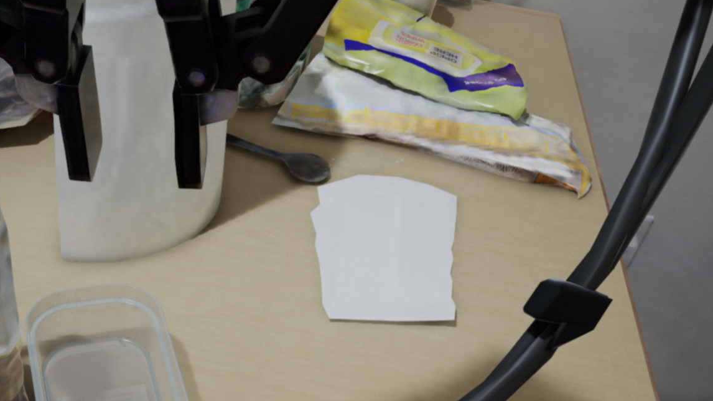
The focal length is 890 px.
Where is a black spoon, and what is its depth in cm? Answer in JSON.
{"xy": [320, 166], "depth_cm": 76.3}
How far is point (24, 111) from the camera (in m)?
0.701
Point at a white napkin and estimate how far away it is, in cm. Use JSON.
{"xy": [402, 246], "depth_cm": 70.8}
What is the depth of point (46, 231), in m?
0.660
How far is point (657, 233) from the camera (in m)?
1.298
